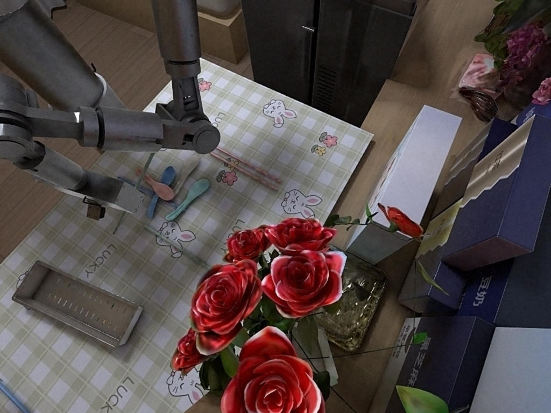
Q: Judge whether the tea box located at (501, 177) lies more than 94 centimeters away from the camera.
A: no
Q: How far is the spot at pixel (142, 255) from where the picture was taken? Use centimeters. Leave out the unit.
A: 70.1
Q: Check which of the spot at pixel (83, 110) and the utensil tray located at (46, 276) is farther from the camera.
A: utensil tray located at (46, 276)
